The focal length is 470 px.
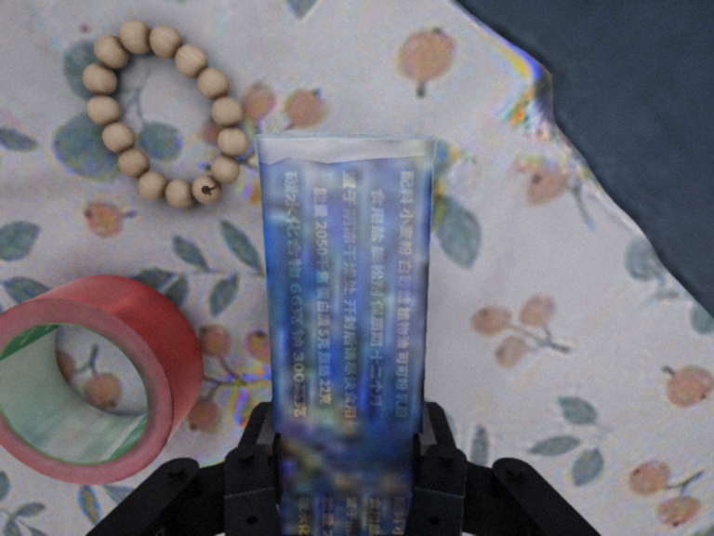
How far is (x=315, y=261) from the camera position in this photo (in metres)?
0.14

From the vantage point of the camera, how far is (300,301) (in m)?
0.14

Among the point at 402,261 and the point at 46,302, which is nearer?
the point at 402,261

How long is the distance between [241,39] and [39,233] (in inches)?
5.93

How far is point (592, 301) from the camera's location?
0.822 feet

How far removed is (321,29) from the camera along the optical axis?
0.22 m

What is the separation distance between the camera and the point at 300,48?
0.22 m

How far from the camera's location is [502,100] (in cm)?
21.2

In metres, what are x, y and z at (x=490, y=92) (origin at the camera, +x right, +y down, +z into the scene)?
(0.061, -0.080, 0.213)

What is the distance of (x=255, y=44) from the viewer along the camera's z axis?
223 mm

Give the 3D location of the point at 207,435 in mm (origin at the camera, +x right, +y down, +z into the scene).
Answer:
(-89, 100, 279)

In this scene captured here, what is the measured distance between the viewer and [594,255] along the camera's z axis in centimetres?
24.4

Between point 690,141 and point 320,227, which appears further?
point 690,141

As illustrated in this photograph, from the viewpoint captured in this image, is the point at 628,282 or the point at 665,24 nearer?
the point at 665,24

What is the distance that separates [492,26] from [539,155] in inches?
2.56

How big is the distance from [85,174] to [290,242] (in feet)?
0.55

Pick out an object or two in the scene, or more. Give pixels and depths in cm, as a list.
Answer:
- wooden bead bracelet (214, 85): 22.0 cm
- red tape roll (110, 453): 24.5 cm
- blue cookie box (346, 412): 14.7 cm

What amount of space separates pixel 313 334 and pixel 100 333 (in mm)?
136
